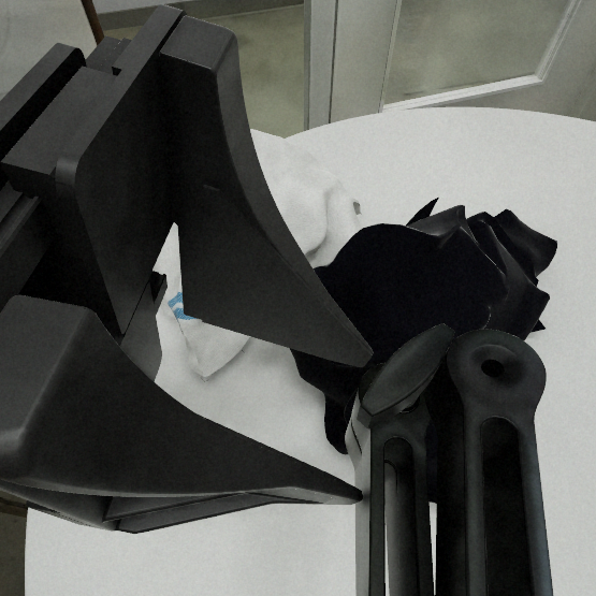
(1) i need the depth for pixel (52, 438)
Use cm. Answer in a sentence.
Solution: Seen from the camera, pixel (52, 438) lies at a depth of 4.5 centimetres.
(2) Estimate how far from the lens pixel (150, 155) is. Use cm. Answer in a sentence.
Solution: In this image, the depth of pixel (150, 155) is roughly 9.5 centimetres.
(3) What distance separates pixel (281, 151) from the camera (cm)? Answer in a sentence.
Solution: The estimated depth of pixel (281, 151) from the camera is 43.9 centimetres.
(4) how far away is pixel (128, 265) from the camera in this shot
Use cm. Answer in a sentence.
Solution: In this image, the depth of pixel (128, 265) is roughly 9.5 centimetres.
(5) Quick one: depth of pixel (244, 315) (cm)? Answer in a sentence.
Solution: Pixel (244, 315) is at a depth of 15.5 centimetres.
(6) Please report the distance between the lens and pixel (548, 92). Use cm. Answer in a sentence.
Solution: The camera is separated from pixel (548, 92) by 148.2 centimetres.
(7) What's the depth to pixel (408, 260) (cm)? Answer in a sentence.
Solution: As far as I can tell, pixel (408, 260) is 24.4 centimetres from the camera.
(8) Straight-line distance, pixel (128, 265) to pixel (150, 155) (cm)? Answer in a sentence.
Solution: A straight line from pixel (128, 265) to pixel (150, 155) would be 2.6 centimetres long.
